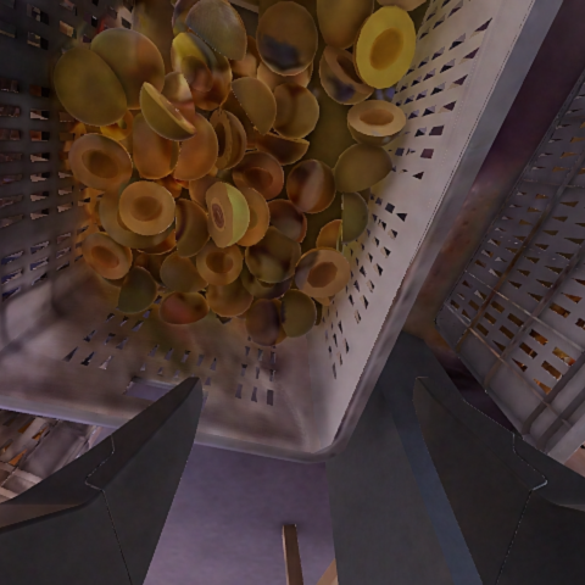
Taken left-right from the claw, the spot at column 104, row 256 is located 24 cm to the left.
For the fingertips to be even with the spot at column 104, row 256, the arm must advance 29 cm.
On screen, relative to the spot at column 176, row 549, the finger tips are higher.
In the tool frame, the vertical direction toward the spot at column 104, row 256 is down.
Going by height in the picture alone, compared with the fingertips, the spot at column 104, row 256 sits higher.
